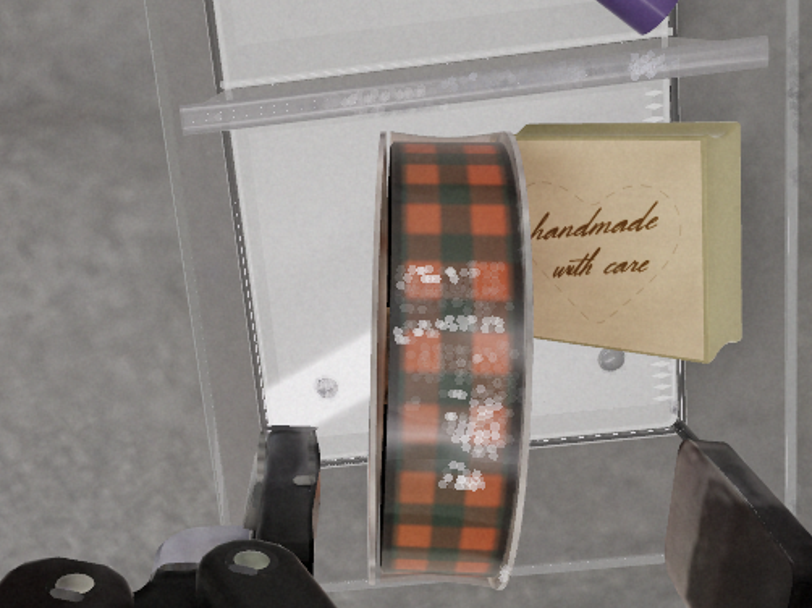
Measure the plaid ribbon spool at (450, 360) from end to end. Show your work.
Real size ≈ 8.7 cm
Edge pixels: (446, 581), (456, 137)
Size in pixels = √((456 − 446)² + (581 − 137)²) = 444 px
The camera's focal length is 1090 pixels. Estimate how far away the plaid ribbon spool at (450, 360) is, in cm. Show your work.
Depth = focal length × real size ÷ size in pixels = 1090 × 8.7 ÷ 444 = 21.4 cm
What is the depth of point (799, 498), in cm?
30.1
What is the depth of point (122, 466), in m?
0.31
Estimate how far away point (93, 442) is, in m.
0.31
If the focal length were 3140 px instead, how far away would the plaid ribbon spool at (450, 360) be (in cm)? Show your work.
Depth = focal length × real size ÷ size in pixels = 3140 × 8.7 ÷ 444 = 61.5 cm
